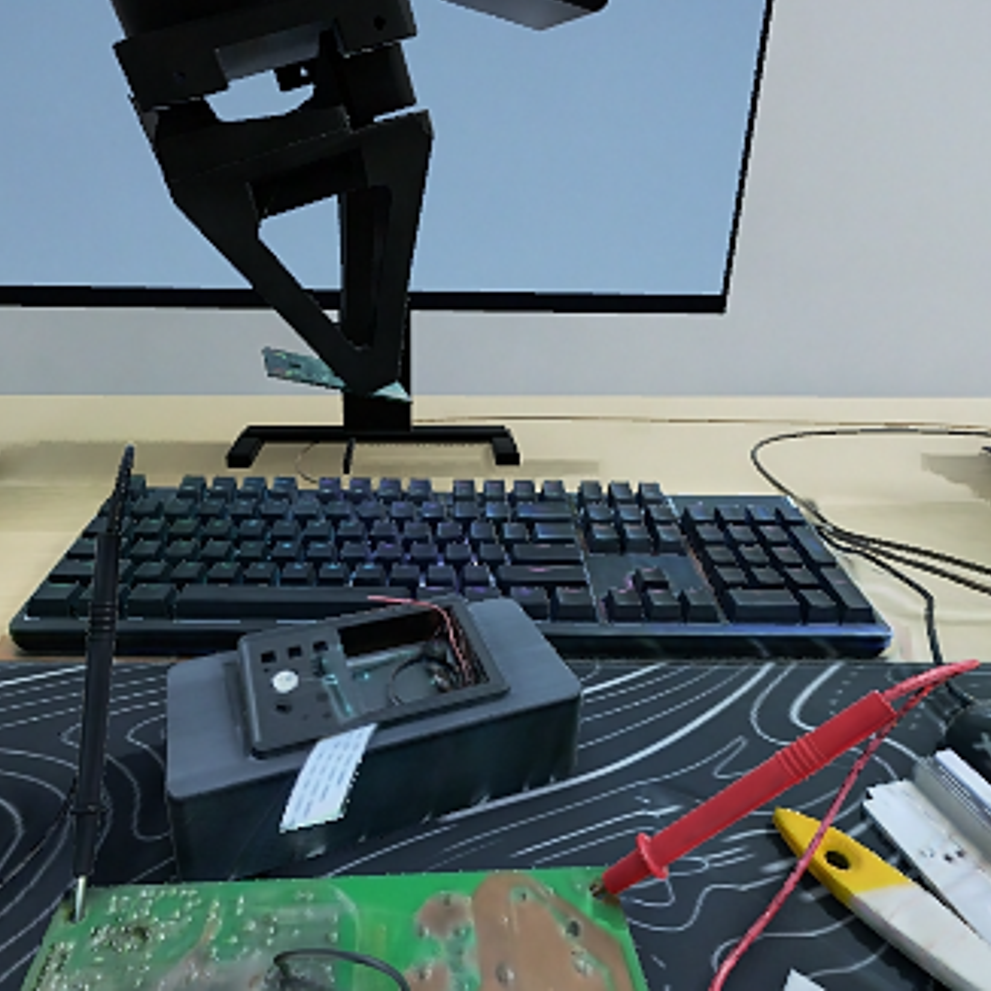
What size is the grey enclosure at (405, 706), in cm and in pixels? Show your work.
Actual size ≈ 14.9 cm
Endpoints: (164, 780), (560, 659)
Size in the image = √((560 − 164)² + (780 − 659)²) = 414 px
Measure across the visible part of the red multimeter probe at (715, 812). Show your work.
Actual size ≈ 9.2 cm
Endpoints: (595, 896), (882, 696)
Size in the image = √((882 − 595)² + (896 − 696)²) = 350 px
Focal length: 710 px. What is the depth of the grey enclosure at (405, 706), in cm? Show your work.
Distance from the camera = focal length × actual size / size in the image = 710 × 14.9 / 414 = 25.6 cm
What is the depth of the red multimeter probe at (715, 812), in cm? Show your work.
Distance from the camera = focal length × actual size / size in the image = 710 × 9.2 / 350 = 18.7 cm
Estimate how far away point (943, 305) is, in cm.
135.5
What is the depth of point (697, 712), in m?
0.321
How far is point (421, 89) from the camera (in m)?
0.477
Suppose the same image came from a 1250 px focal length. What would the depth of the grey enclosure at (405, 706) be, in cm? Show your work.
Distance from the camera = focal length × actual size / size in the image = 1250 × 14.9 / 414 = 45.0 cm
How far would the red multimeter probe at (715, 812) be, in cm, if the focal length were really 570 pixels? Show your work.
Distance from the camera = focal length × actual size / size in the image = 570 × 9.2 / 350 = 15.0 cm
